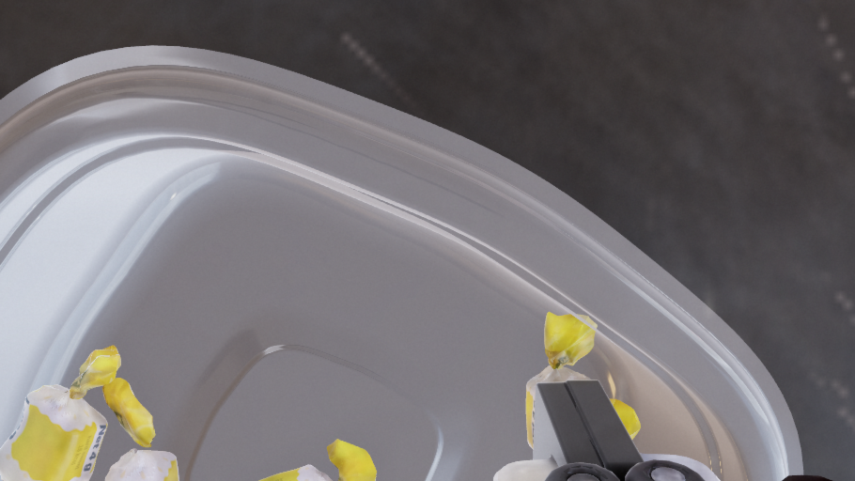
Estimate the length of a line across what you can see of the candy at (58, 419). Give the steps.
True span ≈ 1.8 cm
Opposite edges: (23, 408), (104, 434)
Apparent span = √((104 − 23)² + (434 − 408)²) = 85 px
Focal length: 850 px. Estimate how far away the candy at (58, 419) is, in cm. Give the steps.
Distance = focal length × true span ÷ apparent span = 850 × 1.8 ÷ 85 = 18.0 cm
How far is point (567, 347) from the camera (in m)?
0.196
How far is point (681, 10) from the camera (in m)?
0.191
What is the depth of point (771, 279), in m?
0.206
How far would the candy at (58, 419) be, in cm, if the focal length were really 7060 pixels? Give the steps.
Distance = focal length × true span ÷ apparent span = 7060 × 1.8 ÷ 85 = 149.5 cm
